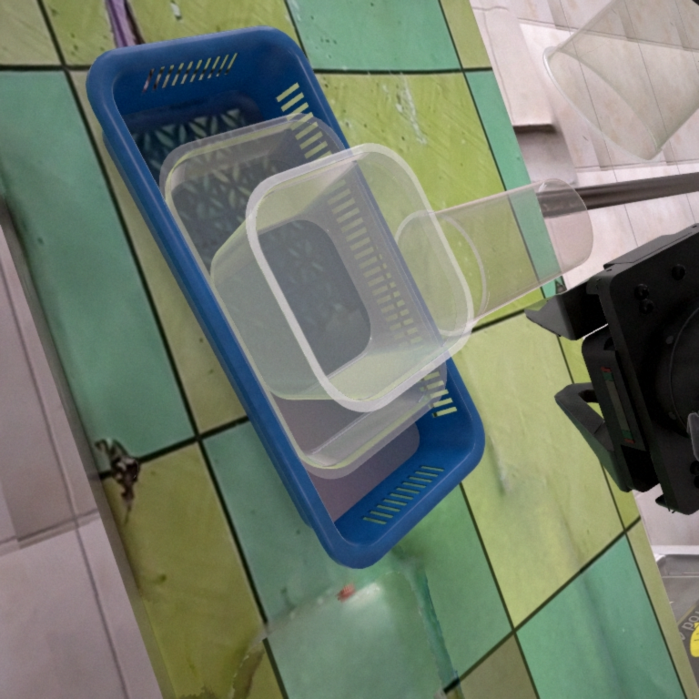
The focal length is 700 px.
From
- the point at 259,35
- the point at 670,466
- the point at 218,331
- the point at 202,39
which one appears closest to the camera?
the point at 670,466

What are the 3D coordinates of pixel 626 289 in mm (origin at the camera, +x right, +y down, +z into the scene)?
(102, -22, 258)

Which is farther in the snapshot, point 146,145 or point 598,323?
point 146,145

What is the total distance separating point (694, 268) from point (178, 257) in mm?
252

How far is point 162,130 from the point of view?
0.44m

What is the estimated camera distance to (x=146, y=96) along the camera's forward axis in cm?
42.5

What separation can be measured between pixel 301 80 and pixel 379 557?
1.026ft

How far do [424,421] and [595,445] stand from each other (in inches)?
8.30

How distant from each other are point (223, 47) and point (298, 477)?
0.26m

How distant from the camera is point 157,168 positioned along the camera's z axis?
1.423ft

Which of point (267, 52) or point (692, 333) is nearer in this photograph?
point (692, 333)

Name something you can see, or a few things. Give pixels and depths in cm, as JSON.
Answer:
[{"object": "clear square container", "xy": [325, 298], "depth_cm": 47.6}, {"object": "blue plastic basket", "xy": [268, 69], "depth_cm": 47.4}]

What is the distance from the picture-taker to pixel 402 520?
1.439ft

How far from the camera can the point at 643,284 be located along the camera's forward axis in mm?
260

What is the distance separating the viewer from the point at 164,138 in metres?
0.44

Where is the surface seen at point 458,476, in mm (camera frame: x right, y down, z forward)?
(74, 86, 476)

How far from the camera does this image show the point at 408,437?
0.52 m

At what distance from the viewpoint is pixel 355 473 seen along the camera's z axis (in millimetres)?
479
